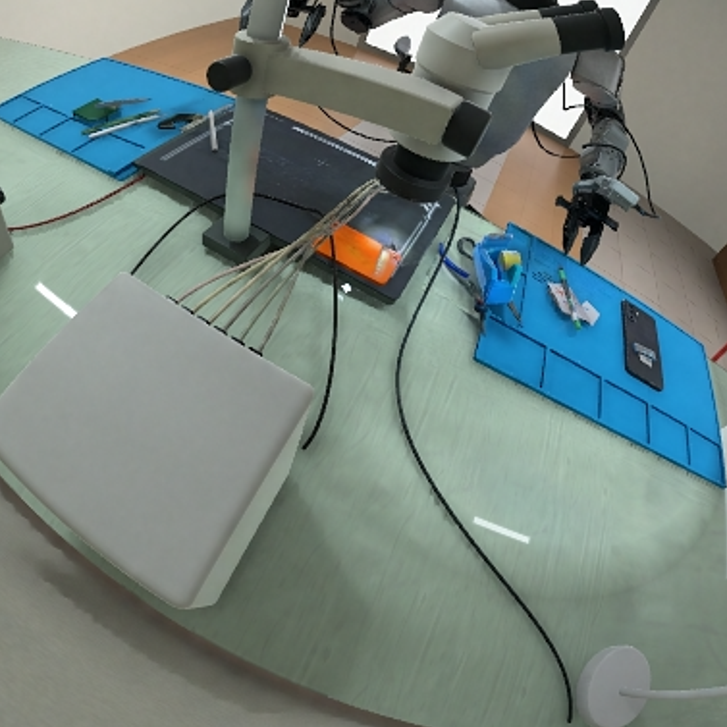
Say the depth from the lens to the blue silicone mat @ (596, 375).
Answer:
Roughly 483 millimeters from the viewpoint.
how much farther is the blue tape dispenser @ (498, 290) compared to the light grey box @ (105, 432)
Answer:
About 295 millimeters further away.
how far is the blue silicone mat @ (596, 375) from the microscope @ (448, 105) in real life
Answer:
About 381 millimeters.
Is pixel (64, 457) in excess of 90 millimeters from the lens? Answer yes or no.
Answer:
Yes
